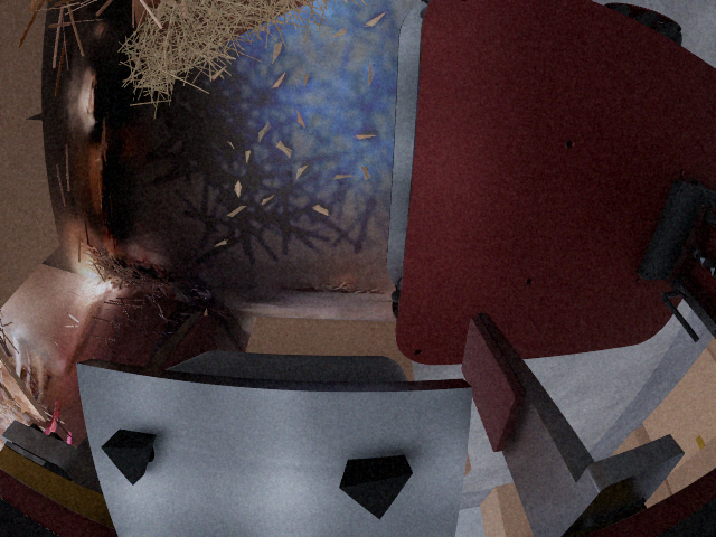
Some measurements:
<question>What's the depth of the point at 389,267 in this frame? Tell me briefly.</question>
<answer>Depth: 63.3 cm.</answer>
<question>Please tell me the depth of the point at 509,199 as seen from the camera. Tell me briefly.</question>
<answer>35.6 cm from the camera.</answer>
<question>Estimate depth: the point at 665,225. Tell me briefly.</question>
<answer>Estimated at 35.1 cm.</answer>
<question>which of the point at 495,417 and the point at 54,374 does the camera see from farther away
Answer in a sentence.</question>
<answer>The point at 54,374, it's more distant.</answer>
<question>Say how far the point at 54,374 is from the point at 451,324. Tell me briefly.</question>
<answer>Close to 89.8 cm.</answer>
